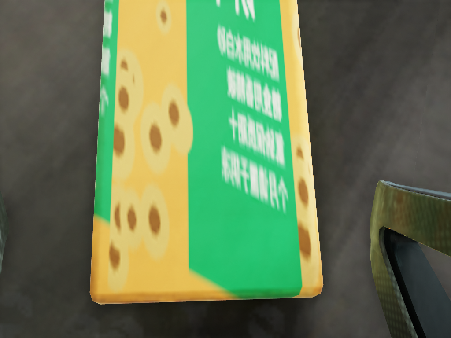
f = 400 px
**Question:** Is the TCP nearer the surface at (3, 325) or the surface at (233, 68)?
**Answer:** That's the surface at (233, 68).

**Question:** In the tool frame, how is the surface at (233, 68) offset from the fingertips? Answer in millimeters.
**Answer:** The TCP reaches the surface at (233, 68) after a tool-frame translation of 12 millimeters right, 30 millimeters up and 17 millimeters forward.

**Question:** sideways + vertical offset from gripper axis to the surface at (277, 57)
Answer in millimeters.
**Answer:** The sideways and vertical offset from the gripper's axis to the surface at (277, 57) is 23 millimeters right and 32 millimeters up.

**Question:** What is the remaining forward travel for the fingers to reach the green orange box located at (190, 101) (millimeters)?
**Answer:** It's 12 millimeters.

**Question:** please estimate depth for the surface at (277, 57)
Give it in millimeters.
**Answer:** Approximately 99 millimeters.

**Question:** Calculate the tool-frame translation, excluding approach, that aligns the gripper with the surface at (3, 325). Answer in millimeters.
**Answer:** To center the surface at (3, 325) on the tool axis, the gripper moves 60 millimeters left and 50 millimeters down.

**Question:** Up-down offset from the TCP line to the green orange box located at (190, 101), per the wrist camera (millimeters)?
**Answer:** Roughly 23 millimeters up.

